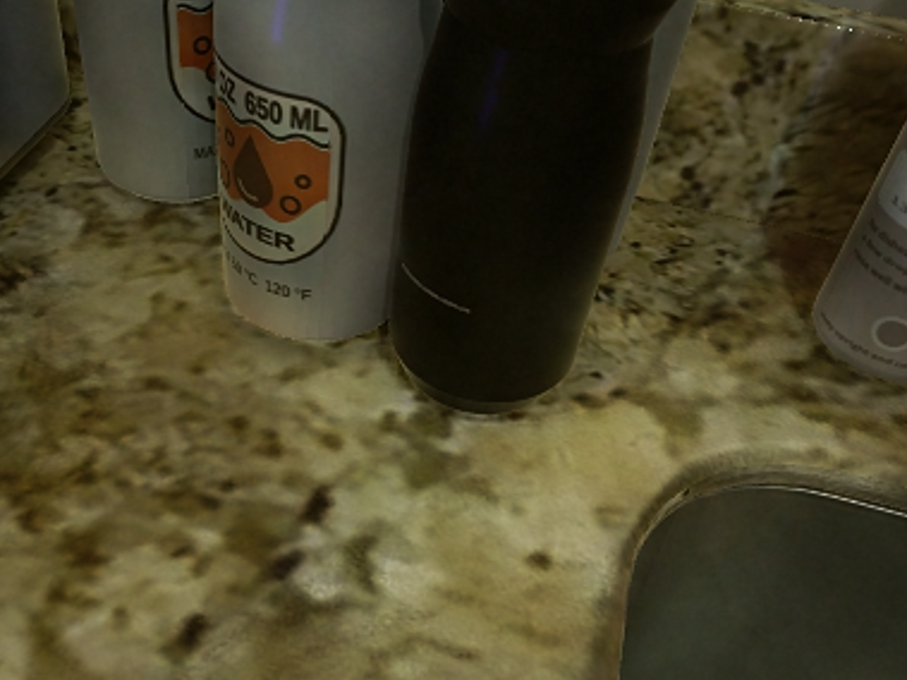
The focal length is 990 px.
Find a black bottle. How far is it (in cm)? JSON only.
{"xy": [501, 82], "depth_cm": 27.4}
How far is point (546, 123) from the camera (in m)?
0.276
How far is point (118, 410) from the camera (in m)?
0.356
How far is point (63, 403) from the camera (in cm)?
35.7
